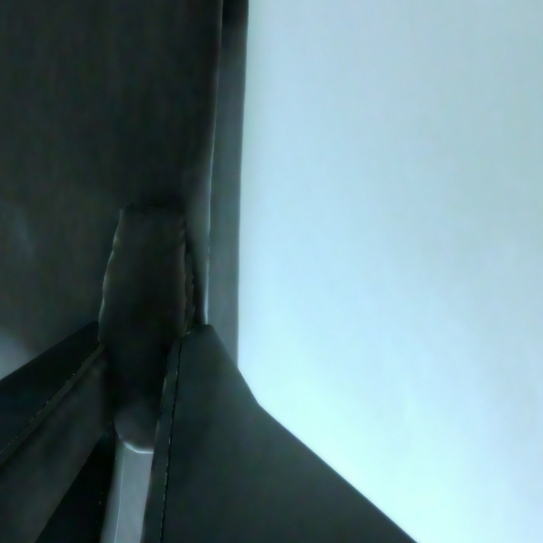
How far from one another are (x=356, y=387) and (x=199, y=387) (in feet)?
0.27

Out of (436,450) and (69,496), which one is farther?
(436,450)

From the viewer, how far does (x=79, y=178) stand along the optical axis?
0.10 meters

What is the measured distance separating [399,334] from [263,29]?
0.205 feet

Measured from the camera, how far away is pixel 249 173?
0.13 meters

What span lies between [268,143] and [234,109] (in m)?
0.02

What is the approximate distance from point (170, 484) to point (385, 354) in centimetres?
10.0

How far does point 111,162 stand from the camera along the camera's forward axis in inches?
3.71

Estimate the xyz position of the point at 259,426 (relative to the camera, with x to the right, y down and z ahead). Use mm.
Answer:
(-1, 13, 62)

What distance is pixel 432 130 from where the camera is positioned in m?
0.13

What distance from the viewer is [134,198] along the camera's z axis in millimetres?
95

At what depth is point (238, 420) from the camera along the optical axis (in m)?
0.06

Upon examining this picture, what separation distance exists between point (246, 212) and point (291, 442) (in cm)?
7.5

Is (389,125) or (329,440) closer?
(389,125)

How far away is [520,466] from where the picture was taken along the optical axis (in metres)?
0.16

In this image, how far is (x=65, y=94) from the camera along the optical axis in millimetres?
93

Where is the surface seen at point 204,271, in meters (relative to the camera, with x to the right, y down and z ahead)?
(-0.009, 0.000, 0.102)

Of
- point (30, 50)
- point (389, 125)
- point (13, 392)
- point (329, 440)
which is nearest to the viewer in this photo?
point (13, 392)

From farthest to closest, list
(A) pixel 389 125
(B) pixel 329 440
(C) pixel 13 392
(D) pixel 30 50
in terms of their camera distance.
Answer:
(B) pixel 329 440 → (A) pixel 389 125 → (D) pixel 30 50 → (C) pixel 13 392

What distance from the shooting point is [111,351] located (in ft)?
0.28

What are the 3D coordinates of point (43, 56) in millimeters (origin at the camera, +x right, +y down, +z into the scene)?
(-28, -27, 92)

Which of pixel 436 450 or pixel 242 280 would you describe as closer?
pixel 242 280

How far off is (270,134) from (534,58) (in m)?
0.05
